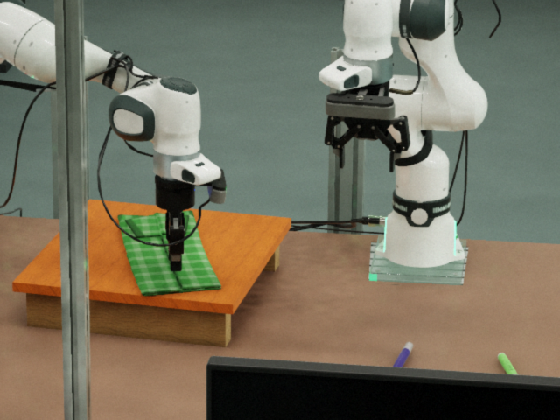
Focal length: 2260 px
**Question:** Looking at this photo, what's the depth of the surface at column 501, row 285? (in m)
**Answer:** 4.67 m.

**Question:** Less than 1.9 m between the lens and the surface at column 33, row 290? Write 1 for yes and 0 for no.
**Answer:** 0

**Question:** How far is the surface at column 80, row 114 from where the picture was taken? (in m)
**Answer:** 3.64 m.

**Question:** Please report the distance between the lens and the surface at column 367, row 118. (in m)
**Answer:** 4.04 m.

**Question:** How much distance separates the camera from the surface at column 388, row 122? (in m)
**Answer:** 4.04 m.

